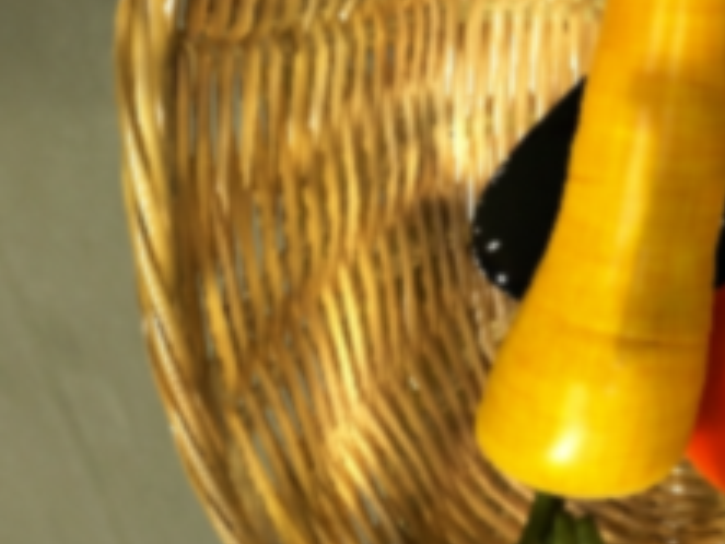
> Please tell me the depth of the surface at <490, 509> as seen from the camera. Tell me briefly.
Estimated at 21.5 cm.
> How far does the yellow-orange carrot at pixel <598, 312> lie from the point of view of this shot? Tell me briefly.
Maybe 16.3 cm.
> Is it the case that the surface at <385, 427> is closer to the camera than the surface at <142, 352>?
yes
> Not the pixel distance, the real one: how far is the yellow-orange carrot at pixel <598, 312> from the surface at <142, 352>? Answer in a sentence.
It comes to 25.0 cm.
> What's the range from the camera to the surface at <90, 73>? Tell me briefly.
Close to 34.0 cm.
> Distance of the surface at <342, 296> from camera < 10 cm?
no
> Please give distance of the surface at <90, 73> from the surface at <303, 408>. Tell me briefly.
About 18.8 cm apart.
